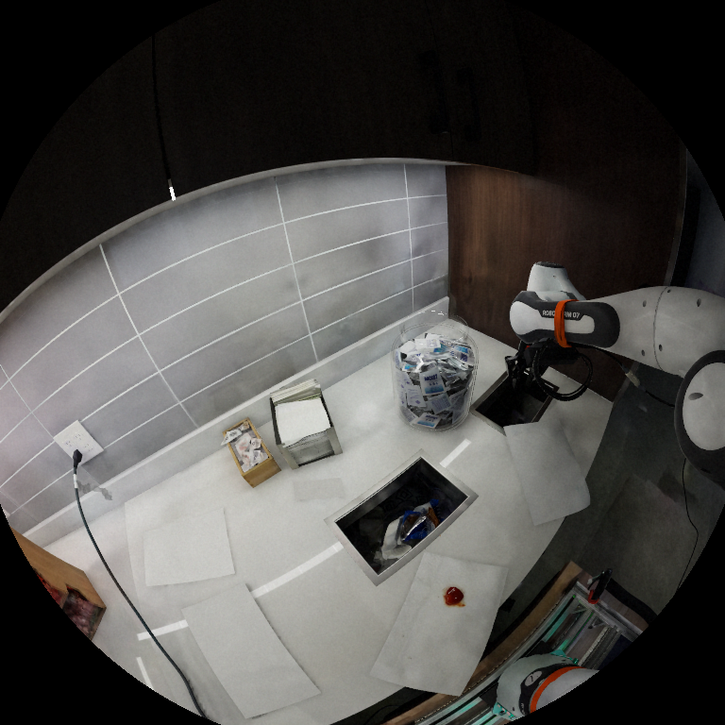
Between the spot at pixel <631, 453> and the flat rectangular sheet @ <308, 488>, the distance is eighty-three inches.
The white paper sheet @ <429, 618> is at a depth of twelve inches.
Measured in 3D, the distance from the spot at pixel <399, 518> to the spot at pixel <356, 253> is twenty-nine inches.
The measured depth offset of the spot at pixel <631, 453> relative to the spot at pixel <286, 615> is thirty-one inches.
